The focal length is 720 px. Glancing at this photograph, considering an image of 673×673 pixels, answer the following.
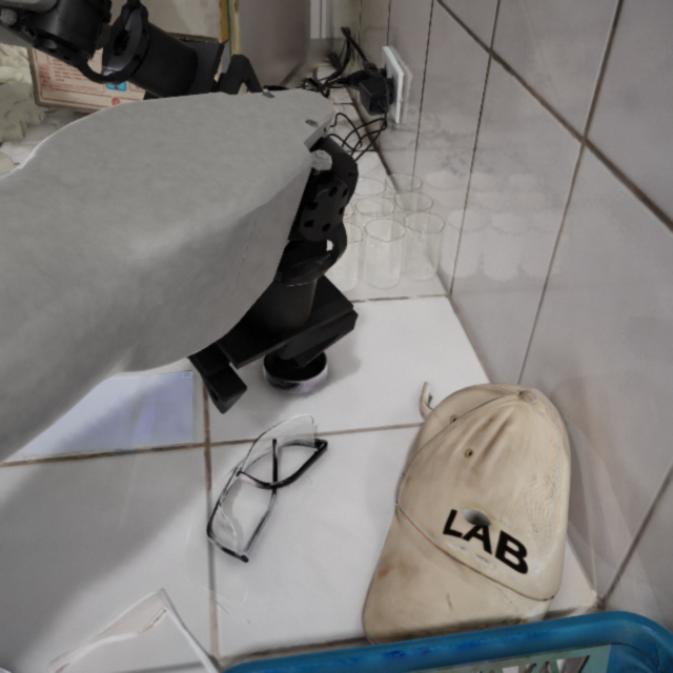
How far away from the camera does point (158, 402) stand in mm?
695

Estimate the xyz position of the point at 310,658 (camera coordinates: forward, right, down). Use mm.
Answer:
(421, -15, 188)

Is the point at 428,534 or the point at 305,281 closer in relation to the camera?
the point at 305,281

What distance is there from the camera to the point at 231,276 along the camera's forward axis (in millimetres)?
335

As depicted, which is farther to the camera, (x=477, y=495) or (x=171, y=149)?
(x=477, y=495)

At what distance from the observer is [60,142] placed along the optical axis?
304mm

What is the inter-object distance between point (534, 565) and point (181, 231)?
35.2 cm

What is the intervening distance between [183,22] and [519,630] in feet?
3.072

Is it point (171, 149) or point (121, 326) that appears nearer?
point (121, 326)

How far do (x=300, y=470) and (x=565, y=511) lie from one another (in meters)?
0.221

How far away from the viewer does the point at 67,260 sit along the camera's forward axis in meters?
0.260

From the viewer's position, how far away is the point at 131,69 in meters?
0.648

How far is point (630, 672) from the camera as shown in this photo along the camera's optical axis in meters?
0.462

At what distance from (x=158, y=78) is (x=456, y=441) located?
1.399 feet

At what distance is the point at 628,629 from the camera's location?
1.476 feet

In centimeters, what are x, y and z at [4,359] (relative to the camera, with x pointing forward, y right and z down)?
(23.5, -10.8, 0.7)

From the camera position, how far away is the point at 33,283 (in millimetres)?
246

